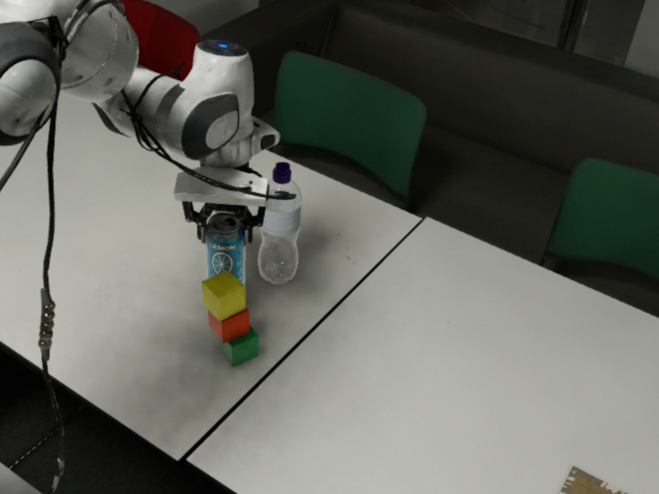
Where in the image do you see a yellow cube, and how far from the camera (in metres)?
(222, 294), 1.200 metres

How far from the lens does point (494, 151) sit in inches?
98.70

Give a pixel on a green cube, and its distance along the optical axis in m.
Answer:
[243,351], 1.274 m

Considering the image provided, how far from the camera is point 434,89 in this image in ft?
8.534

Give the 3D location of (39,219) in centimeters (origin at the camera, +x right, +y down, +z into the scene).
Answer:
(-57.7, -5.5, 154.8)

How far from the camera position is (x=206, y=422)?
119.7 centimetres

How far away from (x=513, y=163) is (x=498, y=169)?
0.068m

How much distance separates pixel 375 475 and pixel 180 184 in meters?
0.509

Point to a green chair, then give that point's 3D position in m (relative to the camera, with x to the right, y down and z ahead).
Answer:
(650, 223), at (0.751, -0.056, 1.803)

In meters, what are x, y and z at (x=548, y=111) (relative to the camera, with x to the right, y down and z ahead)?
(0.694, -0.430, 2.441)

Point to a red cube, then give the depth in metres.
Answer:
[229, 326], 1.238 metres

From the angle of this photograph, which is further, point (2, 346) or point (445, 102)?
point (445, 102)

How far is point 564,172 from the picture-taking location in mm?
2442

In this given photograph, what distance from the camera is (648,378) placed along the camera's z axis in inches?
52.13

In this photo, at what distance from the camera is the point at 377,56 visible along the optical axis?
2680 millimetres

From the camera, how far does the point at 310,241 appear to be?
5.089 feet

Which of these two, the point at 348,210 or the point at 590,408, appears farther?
the point at 348,210

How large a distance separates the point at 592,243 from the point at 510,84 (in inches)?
30.98

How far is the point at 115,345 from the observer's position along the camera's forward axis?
130.4 cm

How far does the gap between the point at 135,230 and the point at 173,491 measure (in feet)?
2.442

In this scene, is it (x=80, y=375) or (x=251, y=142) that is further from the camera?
(x=80, y=375)
